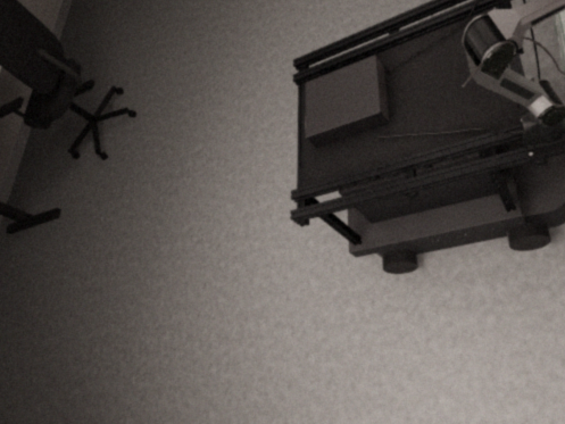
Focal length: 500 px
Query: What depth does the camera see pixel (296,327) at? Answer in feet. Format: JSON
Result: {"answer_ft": 7.3}
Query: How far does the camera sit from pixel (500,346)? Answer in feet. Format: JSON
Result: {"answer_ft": 5.6}
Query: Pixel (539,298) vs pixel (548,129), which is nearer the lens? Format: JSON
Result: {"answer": "pixel (548,129)"}
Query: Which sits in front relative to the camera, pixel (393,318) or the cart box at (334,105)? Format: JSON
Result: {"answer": "cart box at (334,105)"}
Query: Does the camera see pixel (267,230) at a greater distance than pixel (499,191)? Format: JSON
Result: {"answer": true}
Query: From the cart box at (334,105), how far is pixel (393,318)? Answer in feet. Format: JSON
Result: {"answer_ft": 3.0}
